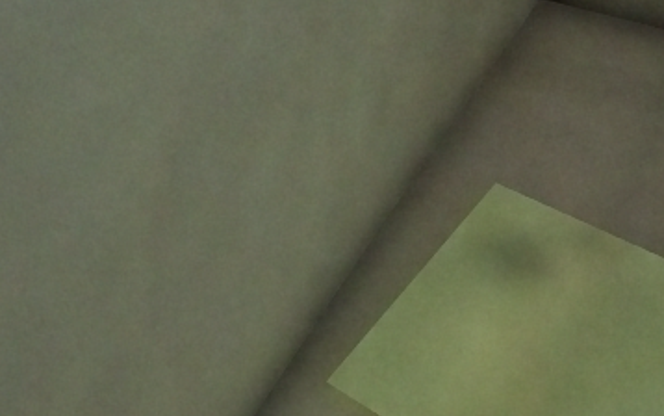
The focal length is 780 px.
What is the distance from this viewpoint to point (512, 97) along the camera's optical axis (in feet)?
0.503

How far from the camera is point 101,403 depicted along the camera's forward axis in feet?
0.217

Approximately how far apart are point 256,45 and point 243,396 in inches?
1.78

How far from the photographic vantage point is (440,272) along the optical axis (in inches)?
4.65

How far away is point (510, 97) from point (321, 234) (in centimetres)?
6.6

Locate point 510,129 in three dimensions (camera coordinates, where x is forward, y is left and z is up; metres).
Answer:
(0.146, -0.033, 0.014)

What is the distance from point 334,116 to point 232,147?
0.023 metres

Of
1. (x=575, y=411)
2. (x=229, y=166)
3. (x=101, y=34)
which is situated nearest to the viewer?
(x=101, y=34)

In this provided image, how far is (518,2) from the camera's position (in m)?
0.162

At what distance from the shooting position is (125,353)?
6.7 centimetres

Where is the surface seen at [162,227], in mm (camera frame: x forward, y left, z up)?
(67, 15, -2)

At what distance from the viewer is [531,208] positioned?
12.9 cm

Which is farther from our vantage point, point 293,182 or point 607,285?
point 607,285

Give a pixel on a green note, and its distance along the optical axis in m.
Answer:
(540, 383), 0.105 m

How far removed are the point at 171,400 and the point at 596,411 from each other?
56 mm

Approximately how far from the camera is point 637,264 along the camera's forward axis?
12.0 centimetres

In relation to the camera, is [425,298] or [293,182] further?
[425,298]

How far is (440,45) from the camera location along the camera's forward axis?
124mm
